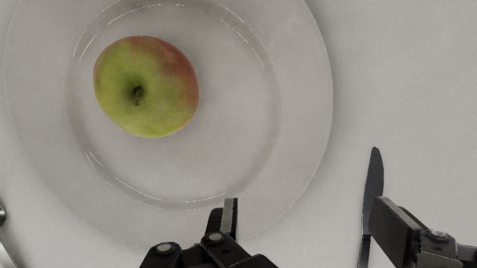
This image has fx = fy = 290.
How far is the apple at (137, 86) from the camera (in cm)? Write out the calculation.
Real span ≈ 6.5 cm
Edges: (93, 86), (198, 86)
Span in pixels = 198 − 93 = 105 px
Distance = focal length × real span ÷ span in pixels = 290 × 6.5 ÷ 105 = 18.0 cm
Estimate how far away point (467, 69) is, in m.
0.246
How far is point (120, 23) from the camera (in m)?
0.226
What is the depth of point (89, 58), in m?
0.233
